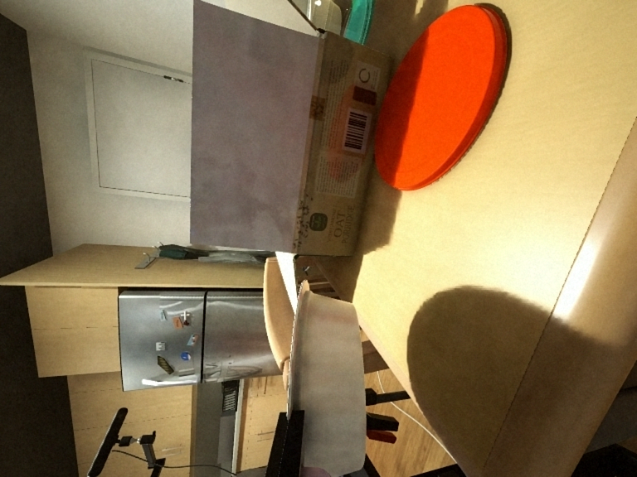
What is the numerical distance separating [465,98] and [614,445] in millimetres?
902

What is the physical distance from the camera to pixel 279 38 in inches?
10.16

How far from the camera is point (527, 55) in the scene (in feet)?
0.49

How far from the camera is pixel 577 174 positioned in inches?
4.81

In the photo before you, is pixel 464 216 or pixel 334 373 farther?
pixel 464 216

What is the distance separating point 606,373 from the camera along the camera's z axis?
0.371 feet

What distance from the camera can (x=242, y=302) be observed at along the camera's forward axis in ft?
5.58

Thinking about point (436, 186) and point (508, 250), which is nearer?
point (508, 250)

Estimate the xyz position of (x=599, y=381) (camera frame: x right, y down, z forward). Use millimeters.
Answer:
(139, 71, 115)

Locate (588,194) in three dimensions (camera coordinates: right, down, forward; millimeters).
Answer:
(137, -23, 118)

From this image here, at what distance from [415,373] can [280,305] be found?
0.37 metres

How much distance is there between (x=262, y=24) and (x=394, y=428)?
0.74m

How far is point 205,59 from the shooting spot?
242 millimetres

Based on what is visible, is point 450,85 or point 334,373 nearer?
point 334,373

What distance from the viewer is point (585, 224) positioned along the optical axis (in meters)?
0.12

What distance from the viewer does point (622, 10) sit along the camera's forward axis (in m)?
0.11

